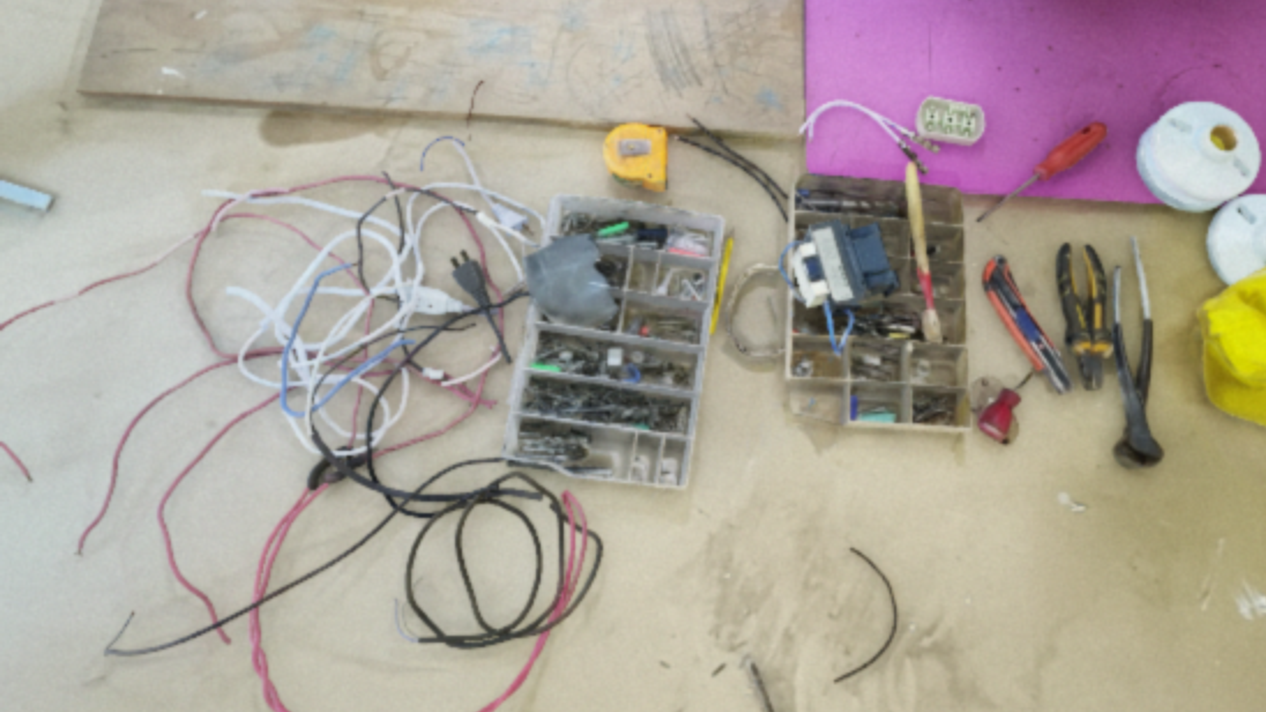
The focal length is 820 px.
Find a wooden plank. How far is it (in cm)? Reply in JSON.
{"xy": [403, 56], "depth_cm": 90.0}
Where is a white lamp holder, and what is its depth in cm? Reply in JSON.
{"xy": [1200, 139], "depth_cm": 86.3}
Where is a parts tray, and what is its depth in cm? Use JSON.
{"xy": [604, 375], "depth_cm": 82.5}
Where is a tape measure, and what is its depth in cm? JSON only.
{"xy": [627, 162], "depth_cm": 86.9}
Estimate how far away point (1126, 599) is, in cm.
80.6
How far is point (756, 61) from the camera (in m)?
0.924
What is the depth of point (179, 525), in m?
0.775
